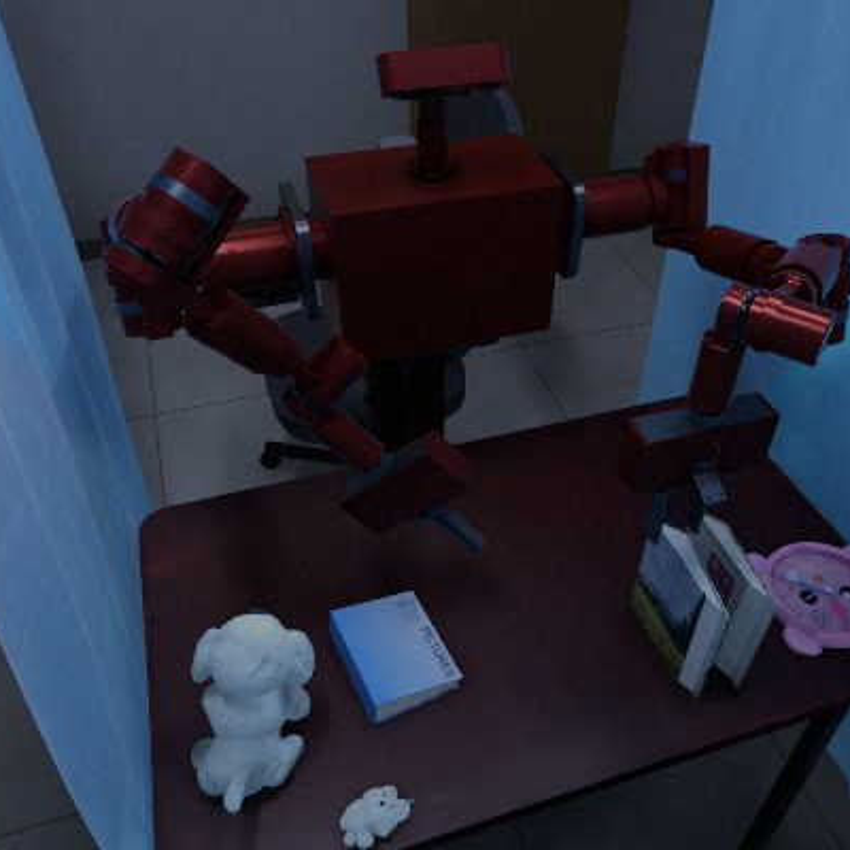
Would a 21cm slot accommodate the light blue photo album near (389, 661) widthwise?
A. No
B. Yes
B
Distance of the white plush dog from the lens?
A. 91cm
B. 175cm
A
